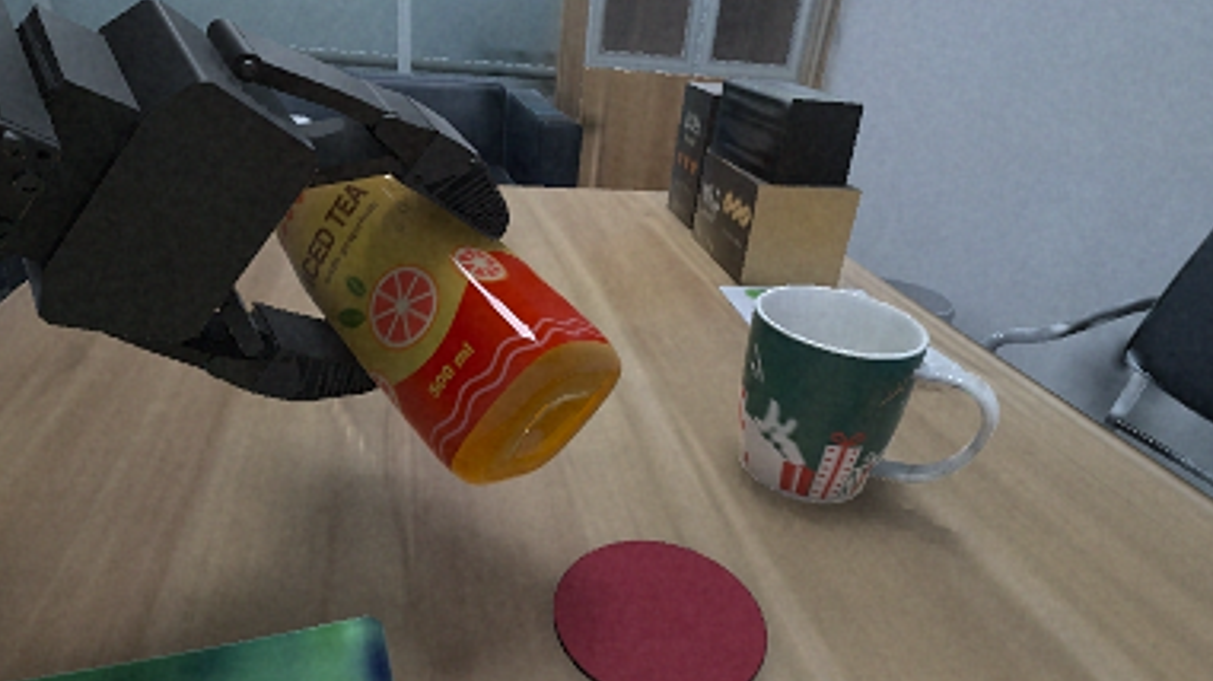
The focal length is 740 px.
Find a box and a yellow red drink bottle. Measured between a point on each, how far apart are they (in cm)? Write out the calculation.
Box: pixel (765, 217), depth: about 67.6 cm
Yellow red drink bottle: pixel (520, 370), depth: about 24.5 cm
Gap in the image plane: about 22.0 cm
Depth gap = 67.6 - 24.5 = 43.1 cm
Total distance = sqrt(gap in the image plane^2 + depth gap^2) = sqrt(22.0^2 + 43.1^2) = 48.4 cm
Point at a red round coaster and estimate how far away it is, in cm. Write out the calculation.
Position in the image: (616, 628)
Edge pixels: (554, 626), (766, 626)
Apparent span = 766 - 554 = 212 px
Real span: about 9.1 cm
Depth = focal length * real span / apparent span = 740 * 9.1 / 212 = 31.8 cm
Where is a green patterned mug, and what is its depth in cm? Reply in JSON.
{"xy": [832, 428], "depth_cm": 37.7}
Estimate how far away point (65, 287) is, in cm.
19.6
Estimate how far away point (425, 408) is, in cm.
25.8
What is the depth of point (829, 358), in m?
0.36
